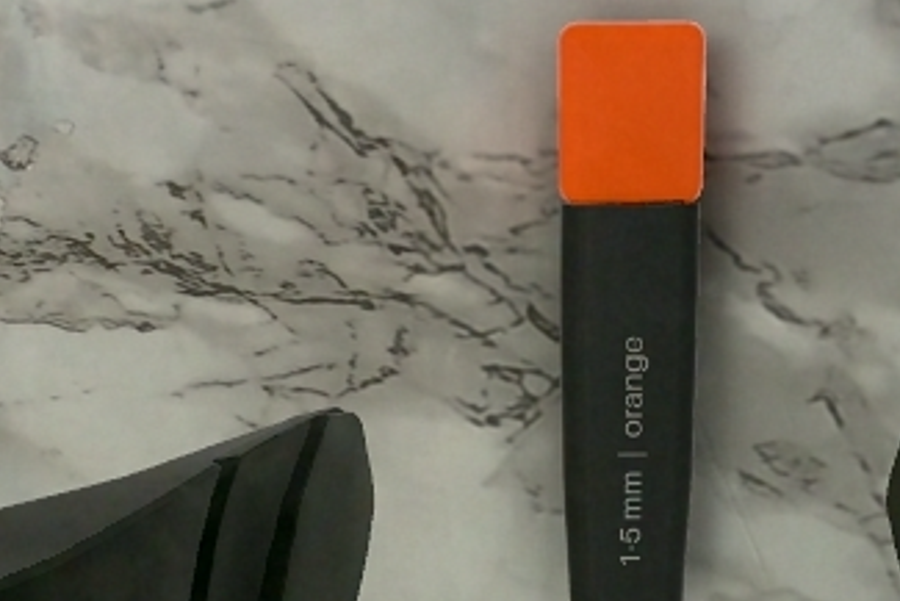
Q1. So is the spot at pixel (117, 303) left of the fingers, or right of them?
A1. Confirmed: left.

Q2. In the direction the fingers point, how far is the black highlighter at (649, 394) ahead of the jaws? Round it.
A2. Approx. 0.05 m.

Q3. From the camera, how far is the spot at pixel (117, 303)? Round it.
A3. I'd say 0.19 m.

